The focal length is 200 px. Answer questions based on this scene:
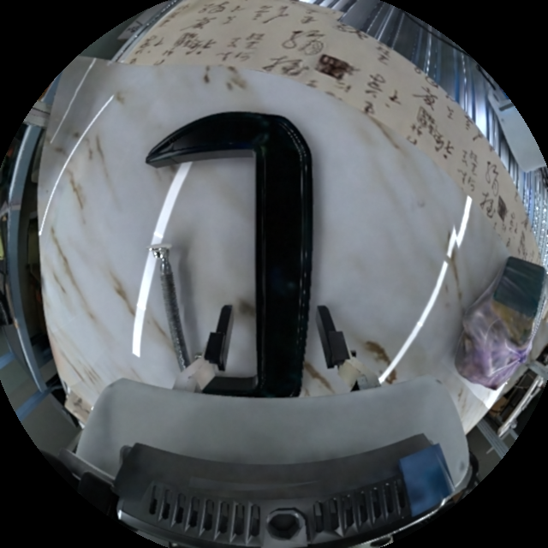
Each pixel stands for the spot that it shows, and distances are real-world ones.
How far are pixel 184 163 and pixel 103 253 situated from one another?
0.137m

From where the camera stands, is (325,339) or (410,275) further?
(410,275)

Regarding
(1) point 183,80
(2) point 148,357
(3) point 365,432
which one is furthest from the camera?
(2) point 148,357

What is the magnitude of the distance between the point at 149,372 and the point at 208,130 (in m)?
0.276

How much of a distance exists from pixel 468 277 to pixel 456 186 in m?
0.118

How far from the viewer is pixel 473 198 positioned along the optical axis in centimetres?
15.4

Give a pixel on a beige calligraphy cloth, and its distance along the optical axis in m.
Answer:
(279, 48), 0.119 m

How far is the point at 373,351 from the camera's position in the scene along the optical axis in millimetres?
196

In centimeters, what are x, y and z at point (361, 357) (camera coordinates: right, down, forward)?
(9.8, 9.3, 19.8)

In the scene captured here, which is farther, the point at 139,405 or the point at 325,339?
the point at 325,339

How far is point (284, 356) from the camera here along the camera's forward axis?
0.182 metres

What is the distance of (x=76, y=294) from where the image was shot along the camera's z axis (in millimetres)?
182

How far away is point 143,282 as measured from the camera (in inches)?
7.00

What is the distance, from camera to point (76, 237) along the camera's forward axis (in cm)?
16.5

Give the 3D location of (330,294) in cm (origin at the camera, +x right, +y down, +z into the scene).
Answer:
(5.2, 1.9, 18.1)

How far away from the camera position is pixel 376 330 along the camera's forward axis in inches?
7.48

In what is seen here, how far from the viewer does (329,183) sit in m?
0.158

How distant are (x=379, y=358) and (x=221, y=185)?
245mm
